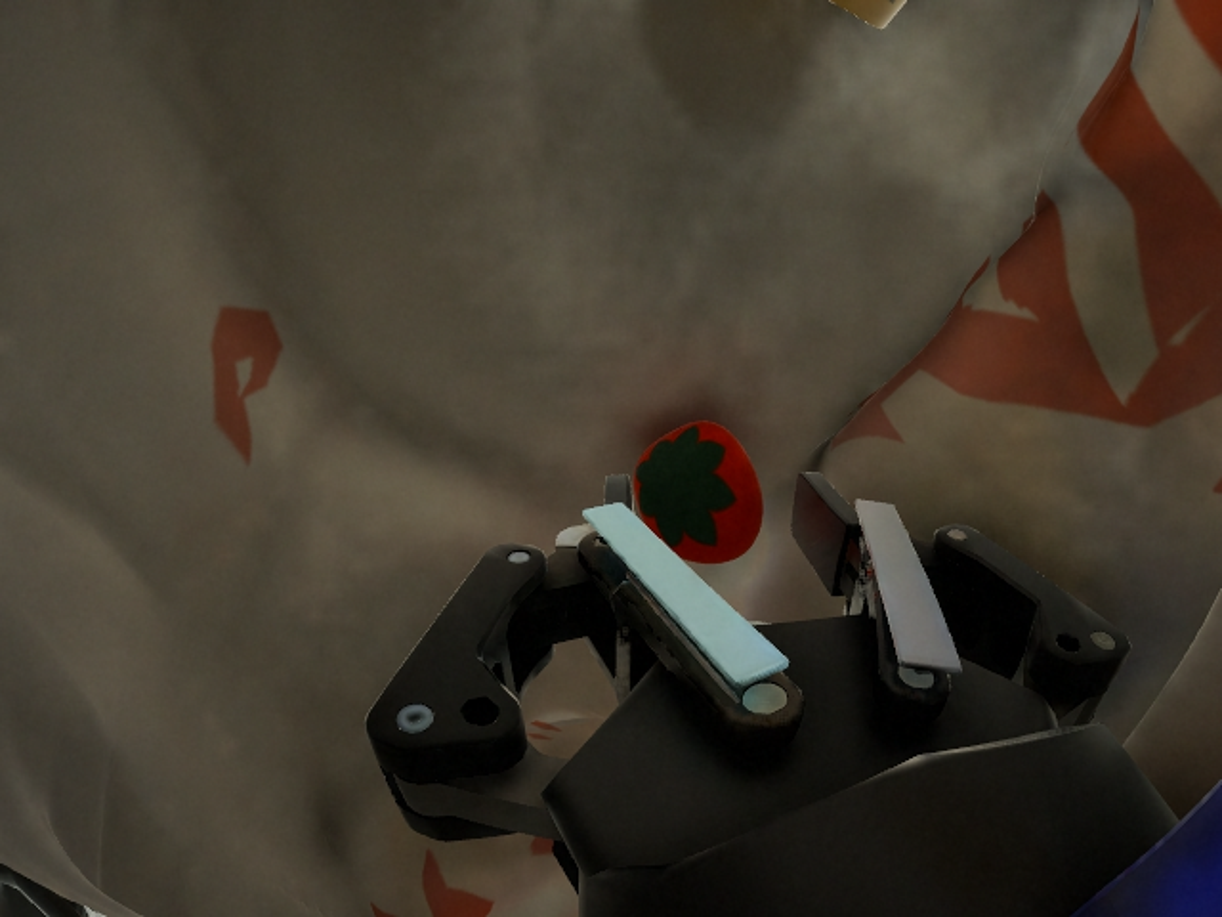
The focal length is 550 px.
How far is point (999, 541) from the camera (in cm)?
12.5
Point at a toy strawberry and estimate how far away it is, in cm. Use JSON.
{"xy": [678, 505], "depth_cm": 16.7}
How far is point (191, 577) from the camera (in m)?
0.10
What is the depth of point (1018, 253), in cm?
12.7
